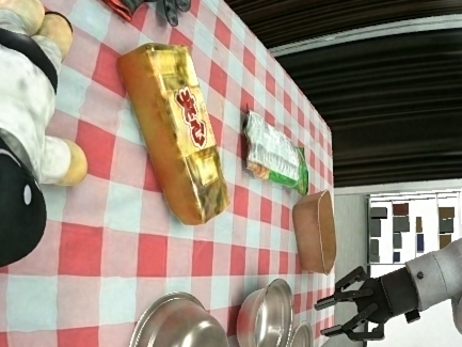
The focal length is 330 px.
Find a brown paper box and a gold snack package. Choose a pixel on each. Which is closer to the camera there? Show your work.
Brown paper box: pixel (321, 257), depth ≈ 60.6 cm
Gold snack package: pixel (177, 101), depth ≈ 27.6 cm
Compare the depths: 27.6 < 60.6
Closer: gold snack package
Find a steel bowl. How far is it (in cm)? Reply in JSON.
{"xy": [261, 317], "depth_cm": 48.3}
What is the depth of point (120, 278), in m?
0.263
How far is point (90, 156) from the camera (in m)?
0.244
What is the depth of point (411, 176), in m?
0.887
